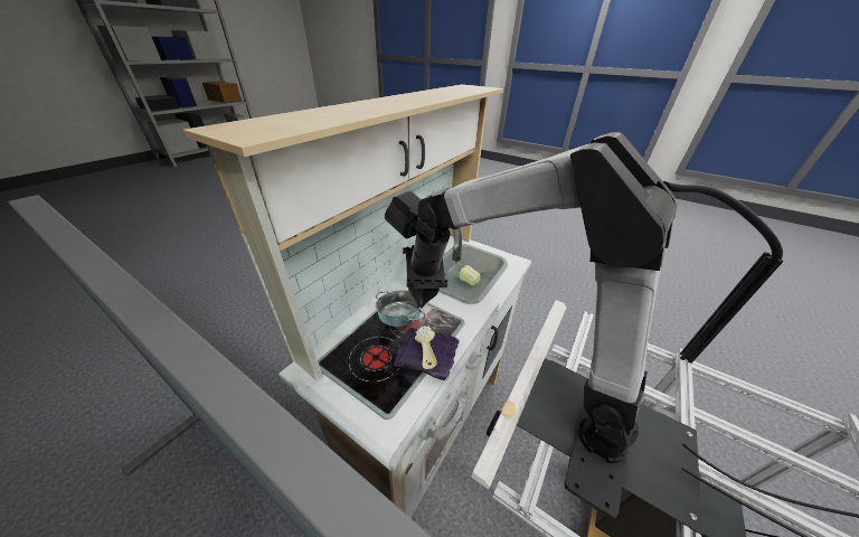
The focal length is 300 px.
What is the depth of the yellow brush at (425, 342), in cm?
60.7
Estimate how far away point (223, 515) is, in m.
0.907
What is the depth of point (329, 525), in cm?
21.7
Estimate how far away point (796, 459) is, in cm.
50.0
